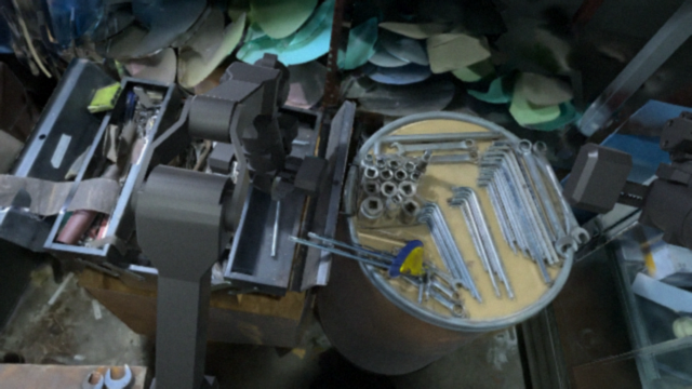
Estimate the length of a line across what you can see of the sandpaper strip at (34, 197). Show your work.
Real size ≈ 5.5 cm
Opposite edges: (33, 212), (36, 178)
Size in the image = sqrt((36 - 33)^2 + (212 - 178)^2) = 34 px
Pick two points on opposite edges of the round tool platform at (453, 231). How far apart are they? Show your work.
Real size ≈ 40.1 cm
Opposite edges: (399, 118), (500, 329)
Size in the image = sqrt((500 - 399)^2 + (329 - 118)^2) = 234 px
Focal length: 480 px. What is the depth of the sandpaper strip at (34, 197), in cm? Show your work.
Depth = focal length * real size / size in the image = 480 * 5.5 / 34 = 77.6 cm
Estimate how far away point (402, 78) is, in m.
1.04
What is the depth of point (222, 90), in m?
0.47
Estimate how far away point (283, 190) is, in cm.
74.0
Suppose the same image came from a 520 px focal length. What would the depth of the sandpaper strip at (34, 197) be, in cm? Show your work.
Depth = focal length * real size / size in the image = 520 * 5.5 / 34 = 84.1 cm
